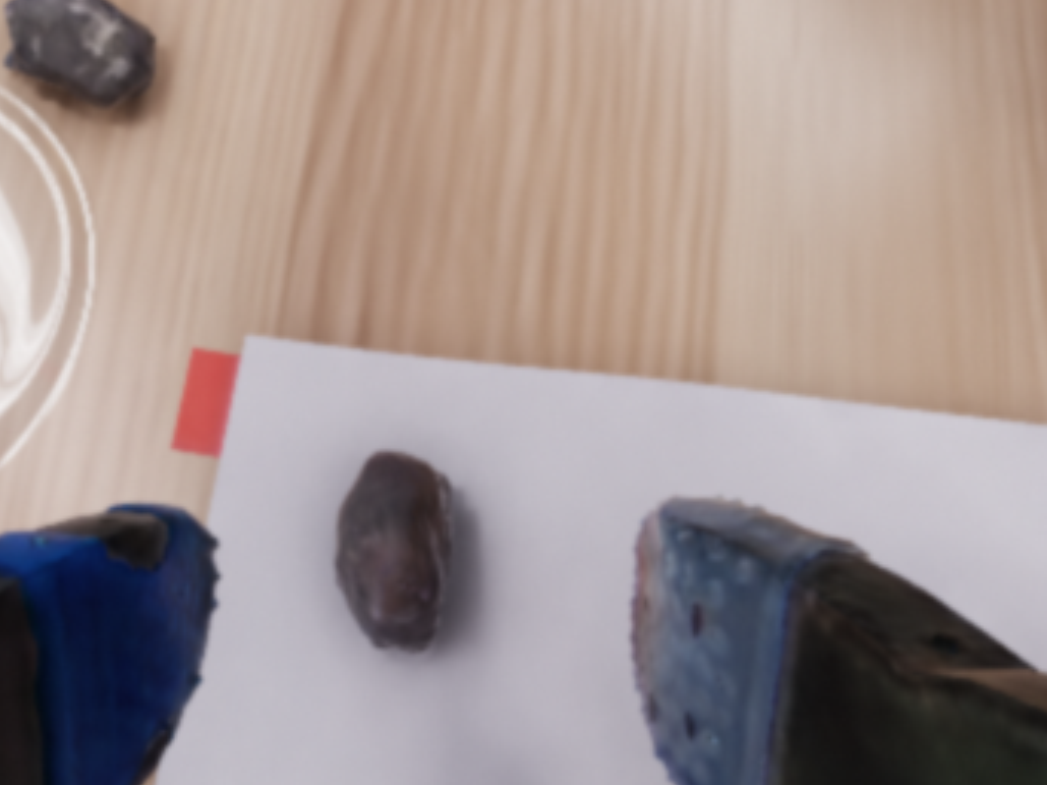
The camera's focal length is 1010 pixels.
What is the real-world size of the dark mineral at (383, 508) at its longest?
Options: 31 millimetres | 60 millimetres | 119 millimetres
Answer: 31 millimetres
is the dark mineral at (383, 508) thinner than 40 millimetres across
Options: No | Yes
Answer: Yes
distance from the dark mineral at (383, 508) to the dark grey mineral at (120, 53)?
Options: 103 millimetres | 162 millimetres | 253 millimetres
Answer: 103 millimetres
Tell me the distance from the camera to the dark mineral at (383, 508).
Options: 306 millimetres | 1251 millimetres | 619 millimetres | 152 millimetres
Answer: 152 millimetres
